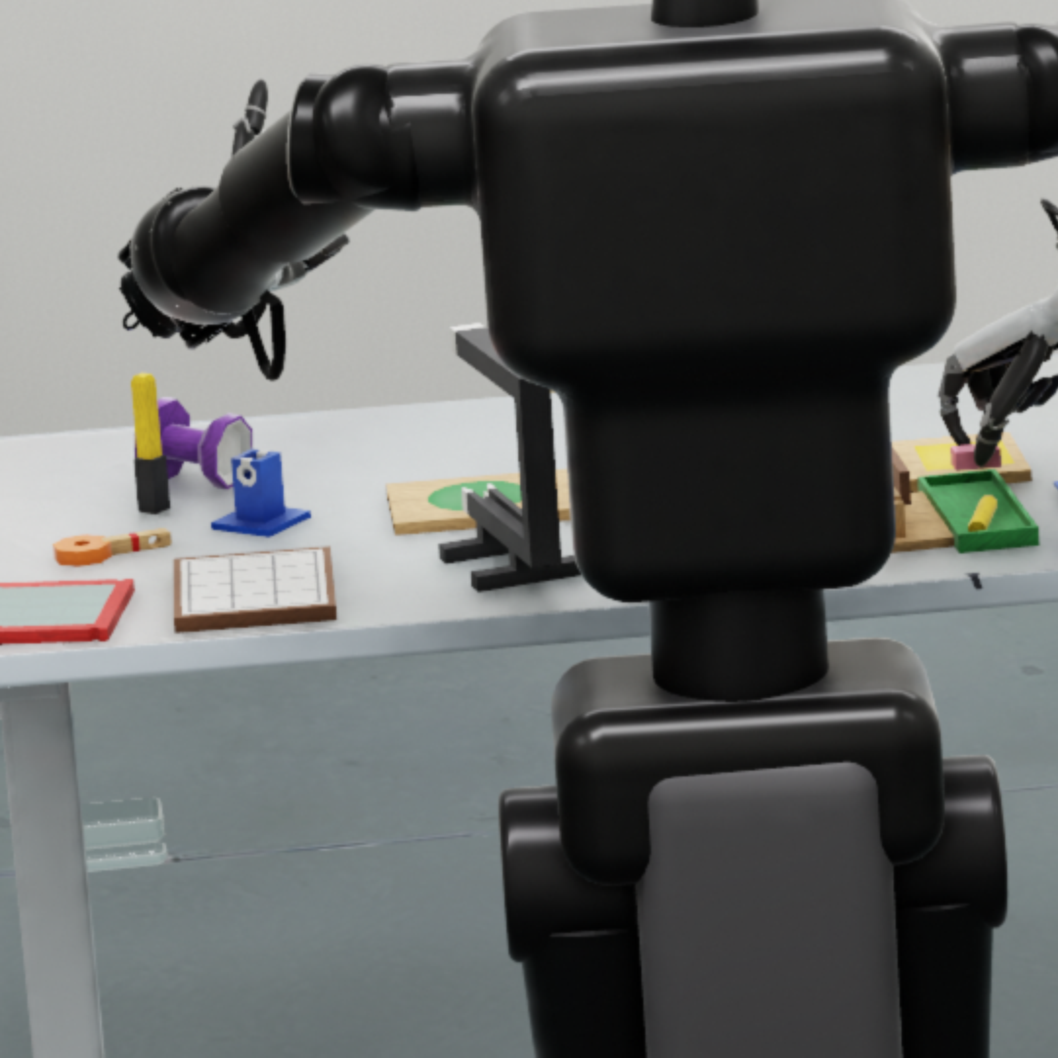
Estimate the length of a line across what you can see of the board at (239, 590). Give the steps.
Physical span ≈ 12.0 cm
Endpoints: (174, 595), (334, 583)
Span in the image = √((334 - 174)² + (595 - 583)²) = 160 px
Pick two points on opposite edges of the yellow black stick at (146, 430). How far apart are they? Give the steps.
Physical span ≈ 11.3 cm
Endpoints: (142, 373), (154, 513)
Span in the image = √((154 - 142)² + (513 - 373)²) = 141 px
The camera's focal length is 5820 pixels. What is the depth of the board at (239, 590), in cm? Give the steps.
Depth = focal length · physical span / span in the image = 5820 · 12.0 / 160 = 436.5 cm
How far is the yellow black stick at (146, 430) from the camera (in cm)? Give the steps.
Depth = focal length · physical span / span in the image = 5820 · 11.3 / 141 = 466.4 cm
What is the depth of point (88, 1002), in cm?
462.9
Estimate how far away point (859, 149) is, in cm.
388.8
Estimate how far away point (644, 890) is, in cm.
405.0
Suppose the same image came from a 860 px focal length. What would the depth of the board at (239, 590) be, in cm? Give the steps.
Depth = focal length · physical span / span in the image = 860 · 12.0 / 160 = 64.5 cm
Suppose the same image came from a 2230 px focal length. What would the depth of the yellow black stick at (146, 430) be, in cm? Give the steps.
Depth = focal length · physical span / span in the image = 2230 · 11.3 / 141 = 178.7 cm
